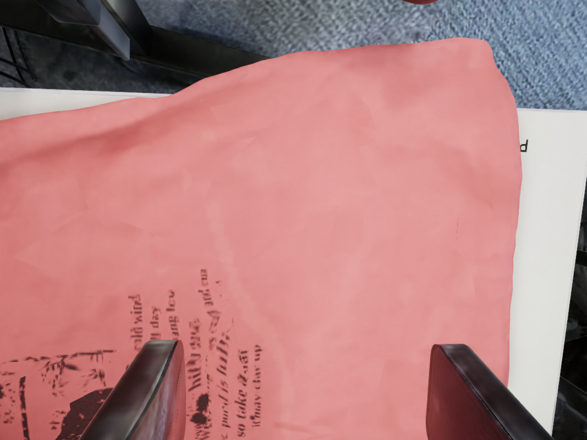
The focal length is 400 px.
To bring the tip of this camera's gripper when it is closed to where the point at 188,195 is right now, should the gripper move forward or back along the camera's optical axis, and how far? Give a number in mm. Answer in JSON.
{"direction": "forward", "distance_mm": 114}

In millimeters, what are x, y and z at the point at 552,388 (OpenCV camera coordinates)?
(160, 104, 254)

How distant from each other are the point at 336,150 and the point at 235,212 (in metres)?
0.060

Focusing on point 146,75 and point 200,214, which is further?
point 146,75

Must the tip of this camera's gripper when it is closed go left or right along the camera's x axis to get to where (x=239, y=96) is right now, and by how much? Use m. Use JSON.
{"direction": "left", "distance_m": 0.028}

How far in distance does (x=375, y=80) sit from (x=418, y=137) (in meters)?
0.037

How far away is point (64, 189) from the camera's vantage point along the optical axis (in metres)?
0.189

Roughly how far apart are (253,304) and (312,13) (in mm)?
854

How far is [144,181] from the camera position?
0.639ft

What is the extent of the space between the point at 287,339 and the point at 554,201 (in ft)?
0.559

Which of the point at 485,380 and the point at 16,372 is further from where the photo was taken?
the point at 16,372

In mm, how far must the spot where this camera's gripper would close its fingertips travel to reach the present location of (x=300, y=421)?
163

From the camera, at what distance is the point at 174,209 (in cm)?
19.9

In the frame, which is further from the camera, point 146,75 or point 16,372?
point 146,75

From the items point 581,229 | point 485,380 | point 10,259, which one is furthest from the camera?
point 581,229

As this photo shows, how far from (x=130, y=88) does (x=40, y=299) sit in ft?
2.560

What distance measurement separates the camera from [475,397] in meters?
0.062

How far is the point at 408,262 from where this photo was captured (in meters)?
0.222

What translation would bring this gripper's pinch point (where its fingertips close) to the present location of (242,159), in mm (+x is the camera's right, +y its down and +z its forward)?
(-27, -63, 115)

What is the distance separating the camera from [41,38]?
32.53 inches

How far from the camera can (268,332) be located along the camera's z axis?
217 mm

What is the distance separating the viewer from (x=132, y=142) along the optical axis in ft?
0.625

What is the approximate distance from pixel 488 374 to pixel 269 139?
6.05 inches

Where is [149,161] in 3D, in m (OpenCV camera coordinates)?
(-0.070, -0.028, 0.194)

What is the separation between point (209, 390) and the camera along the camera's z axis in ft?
0.712

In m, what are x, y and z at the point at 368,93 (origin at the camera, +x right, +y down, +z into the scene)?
(0.038, -0.064, 0.205)

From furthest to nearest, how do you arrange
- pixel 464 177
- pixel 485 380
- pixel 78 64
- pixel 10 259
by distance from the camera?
1. pixel 78 64
2. pixel 464 177
3. pixel 10 259
4. pixel 485 380
